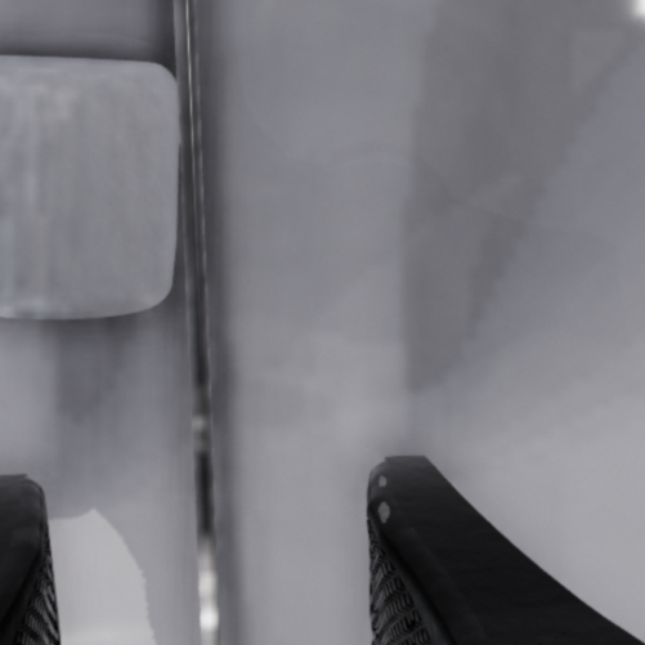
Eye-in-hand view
**Question:** Can you tell how far the spot at pixel (443, 83) is from the camera?
A: 276 mm
B: 64 mm
C: 133 mm
**Answer:** C

**Question:** Give me the range from the camera to the spot at pixel (632, 325).
A: 212 mm
B: 144 mm
**Answer:** B

**Question:** what depth is the thin rod at pixel (201, 421) at
A: 205 mm
B: 317 mm
C: 132 mm
D: 85 mm
**Answer:** C

**Question:** What distance separates the spot at pixel (89, 229) from the camera?
A: 79 mm
B: 114 mm
**Answer:** B

**Question:** In three-dimensional space, how far apart are the thin rod at pixel (201, 421) and the spot at pixel (157, 511)?
A: 32 mm
B: 18 mm
**Answer:** B

**Question:** Does the spot at pixel (486, 162) fall at a range of less than 80 mm from the camera?
A: Yes
B: No
**Answer:** B

**Question:** Depth of the spot at pixel (157, 511) from the viewer?
A: 144 mm
B: 98 mm
C: 212 mm
**Answer:** A

**Question:** Find the depth of the spot at pixel (461, 478).
A: 82 mm
B: 148 mm
C: 266 mm
D: 45 mm
**Answer:** B

